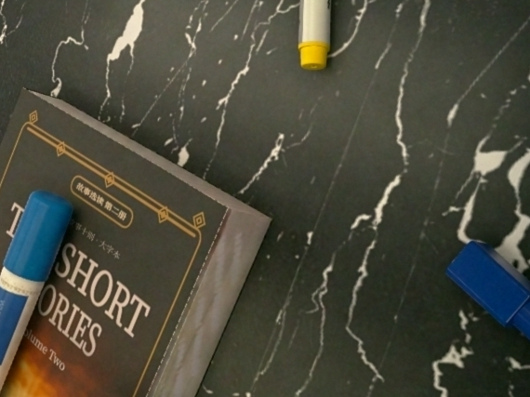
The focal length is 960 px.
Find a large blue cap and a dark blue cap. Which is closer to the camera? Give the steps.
Large blue cap: at (29, 254), depth ~ 37.1 cm
Dark blue cap: at (480, 281), depth ~ 27.1 cm
Comparison: 27.1 < 37.1
Closer to the camera: dark blue cap
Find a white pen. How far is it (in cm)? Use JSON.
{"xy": [316, 28], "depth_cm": 33.2}
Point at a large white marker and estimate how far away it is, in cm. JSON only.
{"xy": [5, 337], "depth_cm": 37.8}
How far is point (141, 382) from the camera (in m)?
0.34
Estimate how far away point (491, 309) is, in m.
0.27
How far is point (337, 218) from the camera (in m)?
0.32
